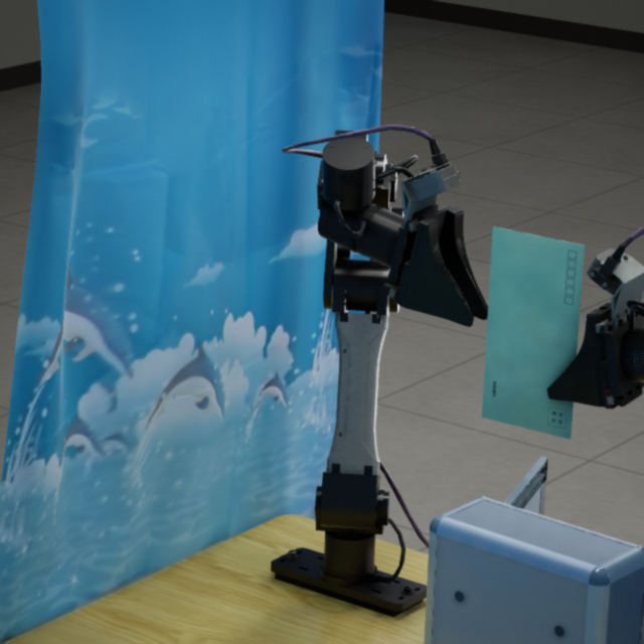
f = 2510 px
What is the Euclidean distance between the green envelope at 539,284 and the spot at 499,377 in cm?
I'd say 12 cm.

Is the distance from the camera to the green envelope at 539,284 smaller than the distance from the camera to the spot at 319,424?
yes

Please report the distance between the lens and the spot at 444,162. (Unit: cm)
Depth: 270 cm.

